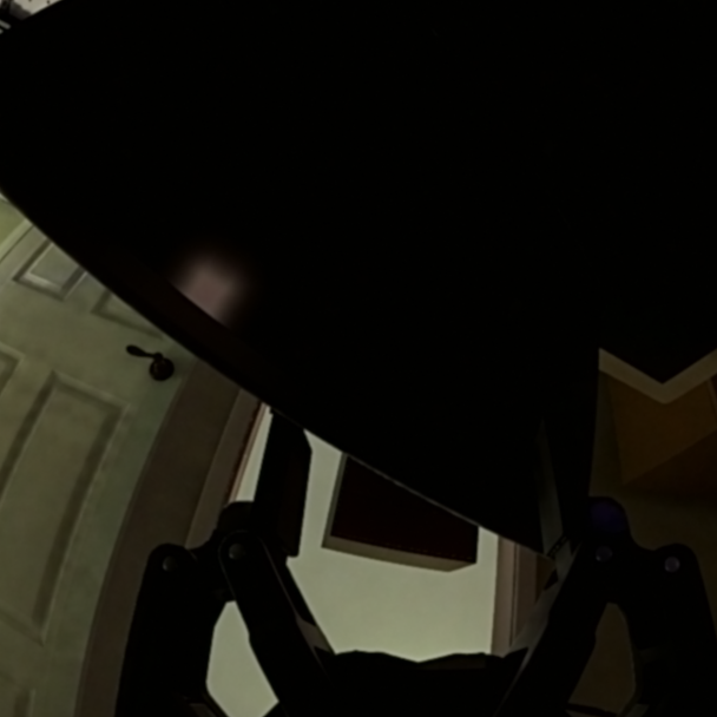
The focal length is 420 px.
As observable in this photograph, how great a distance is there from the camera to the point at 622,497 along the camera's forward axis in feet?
3.848

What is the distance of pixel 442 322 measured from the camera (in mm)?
152

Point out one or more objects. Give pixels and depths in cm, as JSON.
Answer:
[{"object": "laptop", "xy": [413, 251], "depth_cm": 14.7}]

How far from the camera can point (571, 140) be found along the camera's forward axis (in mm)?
224

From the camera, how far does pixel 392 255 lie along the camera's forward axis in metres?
0.139

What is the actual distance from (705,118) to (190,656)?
1.201 ft

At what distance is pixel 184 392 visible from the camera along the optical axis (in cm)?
109.0

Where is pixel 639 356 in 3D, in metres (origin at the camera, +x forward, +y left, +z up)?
(0.382, -0.302, 0.000)

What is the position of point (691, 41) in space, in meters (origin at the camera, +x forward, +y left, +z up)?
(0.141, -0.190, 0.193)

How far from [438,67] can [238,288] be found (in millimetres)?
180

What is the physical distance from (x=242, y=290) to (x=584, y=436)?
0.732 ft

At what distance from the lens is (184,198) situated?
0.305ft

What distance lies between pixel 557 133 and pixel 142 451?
94.5 cm

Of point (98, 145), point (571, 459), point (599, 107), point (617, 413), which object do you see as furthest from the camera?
point (617, 413)

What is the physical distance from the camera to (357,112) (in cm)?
13.9

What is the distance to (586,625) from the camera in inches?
2.67

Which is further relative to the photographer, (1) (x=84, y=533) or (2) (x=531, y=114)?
(1) (x=84, y=533)

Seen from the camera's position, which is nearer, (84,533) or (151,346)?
(84,533)
